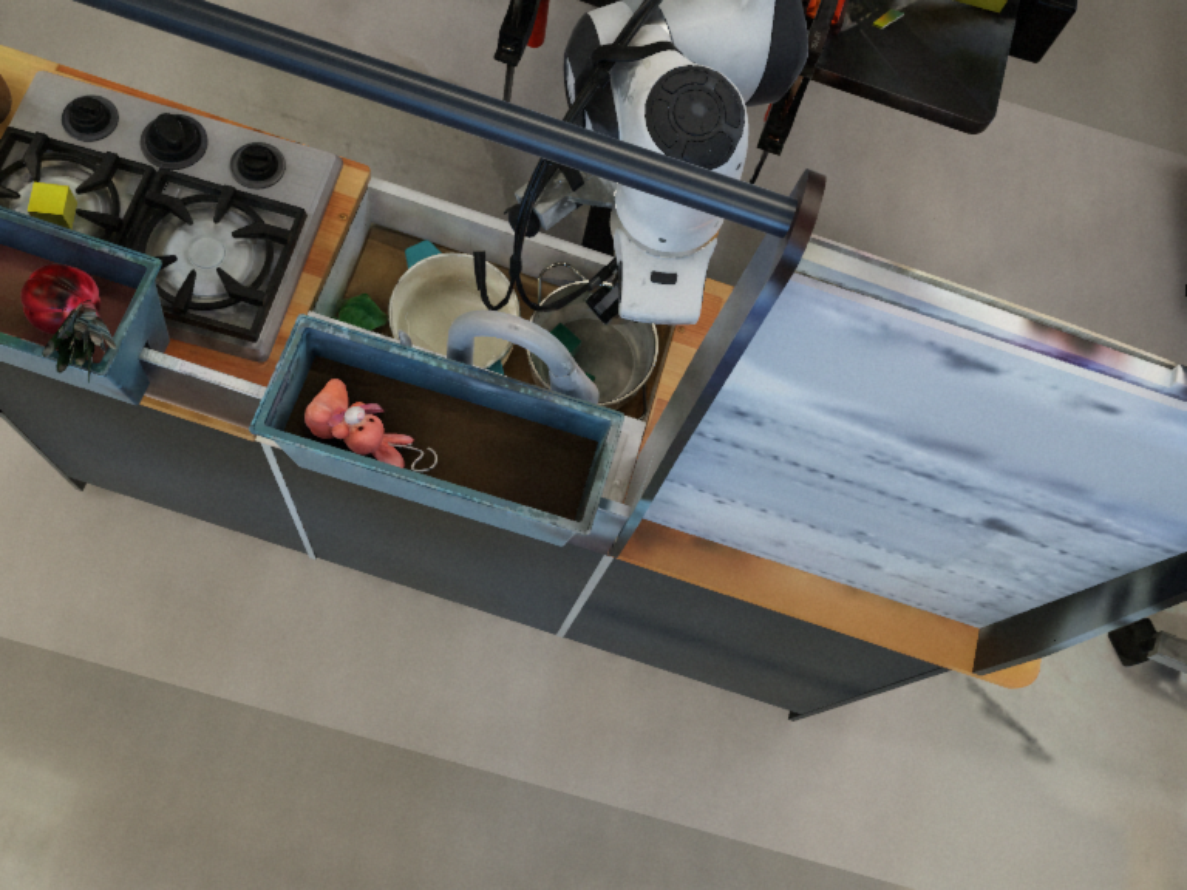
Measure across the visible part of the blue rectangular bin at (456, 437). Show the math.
Physical span ≈ 25.8 cm
Opposite edges: (270, 380), (605, 483)
Span in the image = √((605 - 270)² + (483 - 380)²) = 350 px
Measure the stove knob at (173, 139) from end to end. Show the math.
Physical span ≈ 4.8 cm
Opposite edges: (147, 130), (199, 148)
Span in the image = √((199 - 147)² + (148 - 130)²) = 55 px
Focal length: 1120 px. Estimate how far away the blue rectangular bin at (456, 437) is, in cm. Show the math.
Distance = focal length × physical span / span in the image = 1120 × 25.8 / 350 = 82.6 cm
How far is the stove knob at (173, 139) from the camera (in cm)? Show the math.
Distance = focal length × physical span / span in the image = 1120 × 4.8 / 55 = 97.7 cm
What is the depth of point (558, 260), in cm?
111.5
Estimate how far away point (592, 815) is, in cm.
146.8
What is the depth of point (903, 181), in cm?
186.2
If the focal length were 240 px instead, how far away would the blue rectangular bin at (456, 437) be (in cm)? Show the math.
Distance = focal length × physical span / span in the image = 240 × 25.8 / 350 = 17.7 cm
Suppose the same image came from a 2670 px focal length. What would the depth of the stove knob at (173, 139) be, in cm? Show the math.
Distance = focal length × physical span / span in the image = 2670 × 4.8 / 55 = 233.0 cm
